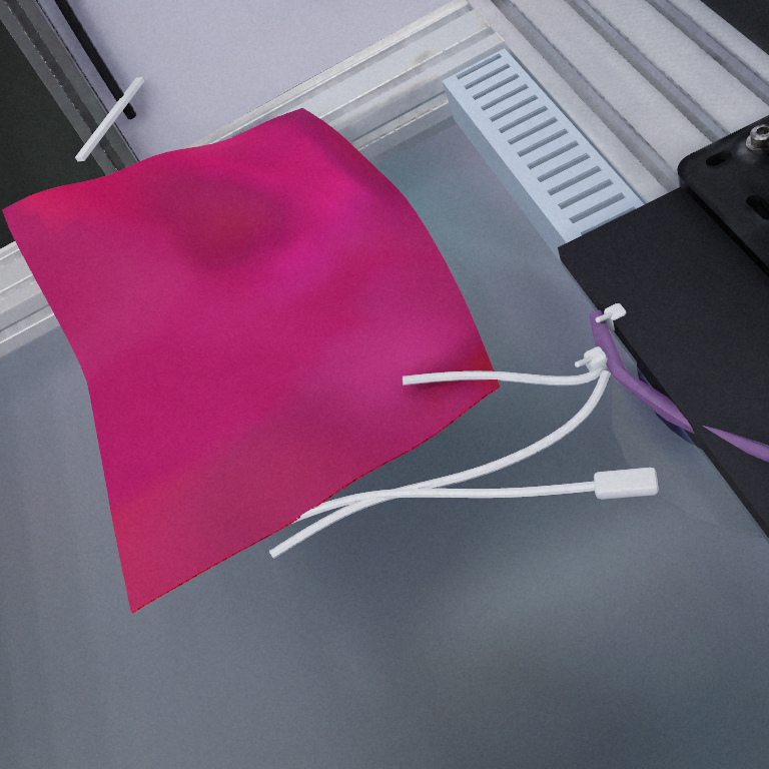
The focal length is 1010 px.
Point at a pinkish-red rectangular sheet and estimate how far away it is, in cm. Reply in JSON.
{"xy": [280, 284], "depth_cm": 48.6}
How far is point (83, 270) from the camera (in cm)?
50.8
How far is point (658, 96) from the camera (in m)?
0.49
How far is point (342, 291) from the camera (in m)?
0.47
